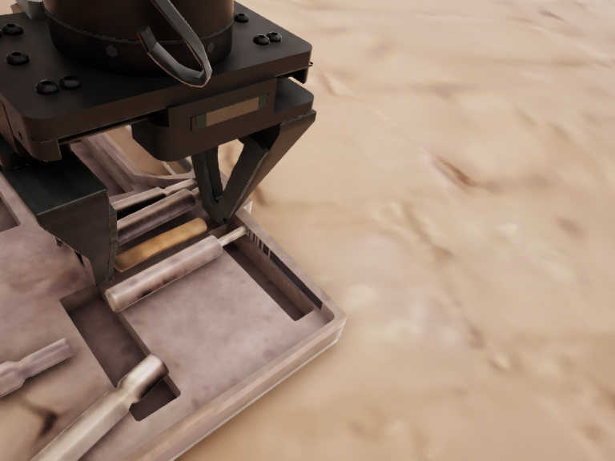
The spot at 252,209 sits 0.282 m from the camera.
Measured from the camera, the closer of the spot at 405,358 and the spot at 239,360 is the spot at 239,360.
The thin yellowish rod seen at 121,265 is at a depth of 0.212 m.
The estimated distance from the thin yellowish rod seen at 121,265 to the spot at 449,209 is 0.202 m.
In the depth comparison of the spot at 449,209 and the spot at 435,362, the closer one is the spot at 435,362.
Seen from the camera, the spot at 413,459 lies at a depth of 0.190 m.
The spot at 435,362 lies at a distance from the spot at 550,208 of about 0.166 m.
